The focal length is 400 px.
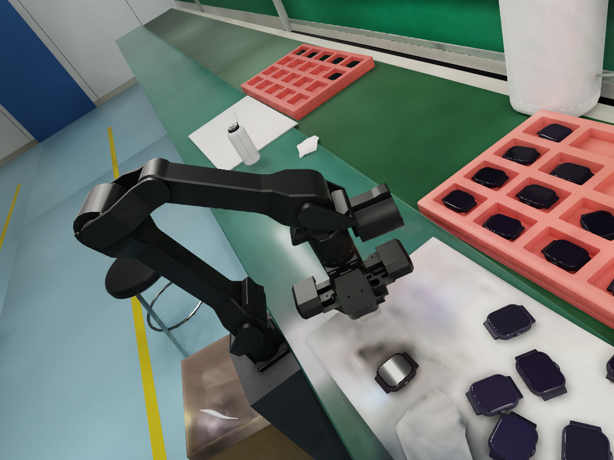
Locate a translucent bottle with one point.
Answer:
(247, 151)

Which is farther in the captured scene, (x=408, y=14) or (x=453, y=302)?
(x=408, y=14)

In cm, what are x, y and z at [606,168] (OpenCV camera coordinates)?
(50.0, -10.4, 67.2)

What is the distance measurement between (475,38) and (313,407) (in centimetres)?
99.2

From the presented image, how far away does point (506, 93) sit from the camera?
0.984 m

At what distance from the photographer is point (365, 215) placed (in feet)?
1.723

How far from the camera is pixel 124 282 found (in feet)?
5.222

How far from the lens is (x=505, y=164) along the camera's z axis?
770 millimetres

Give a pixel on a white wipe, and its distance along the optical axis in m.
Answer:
(434,421), 0.525 m

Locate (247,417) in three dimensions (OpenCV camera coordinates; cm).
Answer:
(-16.6, 52.7, 112.9)

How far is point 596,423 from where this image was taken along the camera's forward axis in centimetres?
46.0

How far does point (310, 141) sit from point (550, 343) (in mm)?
823

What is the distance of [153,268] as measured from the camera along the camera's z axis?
0.535 m

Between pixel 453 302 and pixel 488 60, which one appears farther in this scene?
pixel 488 60

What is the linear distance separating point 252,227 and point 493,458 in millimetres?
697

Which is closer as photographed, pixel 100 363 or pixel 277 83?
pixel 277 83

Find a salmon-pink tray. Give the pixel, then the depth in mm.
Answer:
(296, 97), 1408 mm

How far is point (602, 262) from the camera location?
1.856 ft

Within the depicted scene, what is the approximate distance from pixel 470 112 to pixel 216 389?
3.521ft

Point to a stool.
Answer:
[125,279]

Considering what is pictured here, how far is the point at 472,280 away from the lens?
2.130 feet
